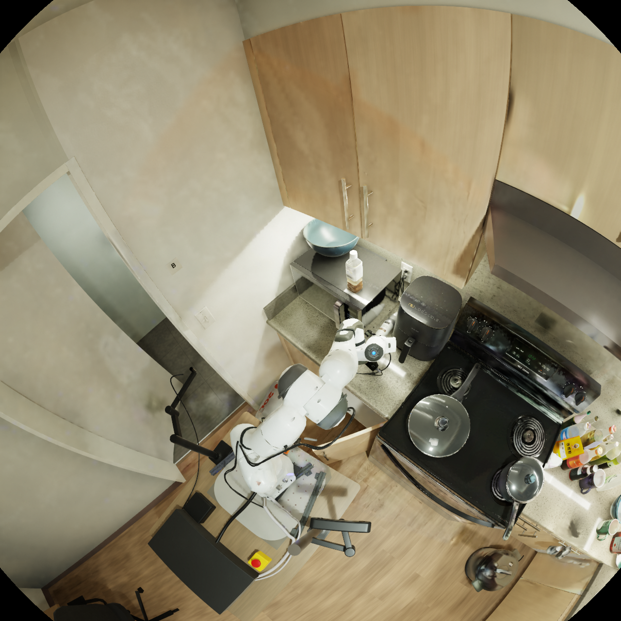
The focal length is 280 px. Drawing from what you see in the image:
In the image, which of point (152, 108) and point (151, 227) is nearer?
point (152, 108)

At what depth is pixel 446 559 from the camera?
1180 millimetres

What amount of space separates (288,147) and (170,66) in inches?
21.08

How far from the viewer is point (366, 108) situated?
596 mm

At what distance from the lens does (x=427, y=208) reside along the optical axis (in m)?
0.692

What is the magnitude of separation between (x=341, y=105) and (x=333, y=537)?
2.270m

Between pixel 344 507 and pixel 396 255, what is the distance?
121.6 cm

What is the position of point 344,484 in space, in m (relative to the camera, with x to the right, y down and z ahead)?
(0.149, 0.759, 1.040)

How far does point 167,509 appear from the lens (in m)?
1.012

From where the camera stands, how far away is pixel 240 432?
83.5 centimetres

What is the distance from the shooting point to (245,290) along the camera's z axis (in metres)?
1.342

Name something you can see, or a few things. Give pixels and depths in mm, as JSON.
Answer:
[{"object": "cabinet door", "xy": [294, 88], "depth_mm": 688}, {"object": "clear glass pan lid", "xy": [447, 421], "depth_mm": 915}, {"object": "bottle", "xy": [573, 461], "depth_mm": 696}, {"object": "oven door", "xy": [425, 482], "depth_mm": 1034}, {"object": "black air fryer", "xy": [433, 306], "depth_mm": 1108}]

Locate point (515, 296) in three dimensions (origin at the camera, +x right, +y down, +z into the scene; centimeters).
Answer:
(83.9, -5.9, 92.3)

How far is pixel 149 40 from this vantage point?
0.444 metres

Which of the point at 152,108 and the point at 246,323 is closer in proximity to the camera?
the point at 152,108

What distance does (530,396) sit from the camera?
978 millimetres

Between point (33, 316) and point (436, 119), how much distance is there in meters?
1.810

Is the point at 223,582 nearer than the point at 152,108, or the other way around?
the point at 152,108
